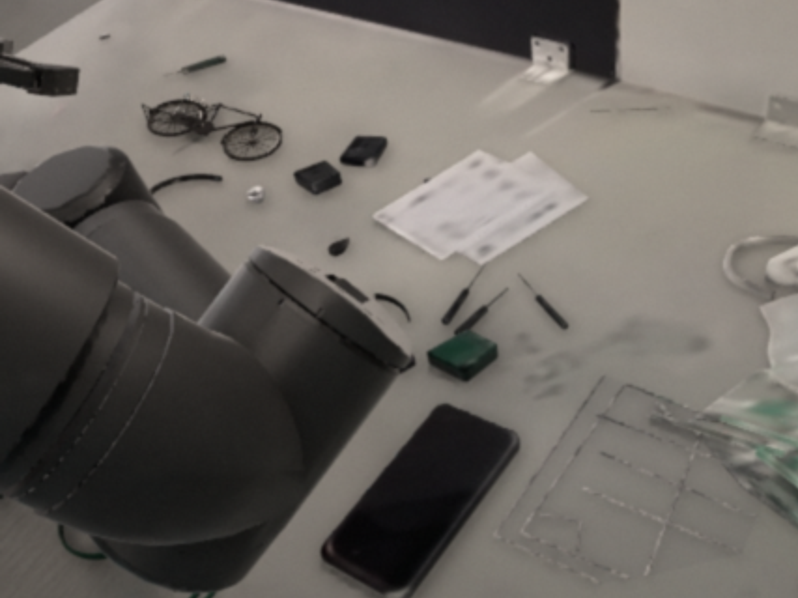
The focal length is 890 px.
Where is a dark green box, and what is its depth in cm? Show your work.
Pixel: (462, 352)
Edge pixels: (441, 369), (491, 342)
Apparent size = √((491 − 441)² + (369 − 342)²) = 57 px
Real size ≈ 4.9 cm
Depth = focal length × real size / apparent size = 890 × 4.9 / 57 = 76.5 cm
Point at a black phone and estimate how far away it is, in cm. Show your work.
Pixel: (395, 569)
Edge pixels: (358, 582), (480, 416)
Apparent size = √((480 − 358)² + (582 − 416)²) = 206 px
Real size ≈ 15.8 cm
Depth = focal length × real size / apparent size = 890 × 15.8 / 206 = 68.3 cm
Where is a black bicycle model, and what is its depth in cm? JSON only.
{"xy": [195, 126], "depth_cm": 102.9}
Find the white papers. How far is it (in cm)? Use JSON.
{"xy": [438, 223], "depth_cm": 88.7}
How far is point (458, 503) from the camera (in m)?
0.656
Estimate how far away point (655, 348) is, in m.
0.757
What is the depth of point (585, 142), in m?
0.963
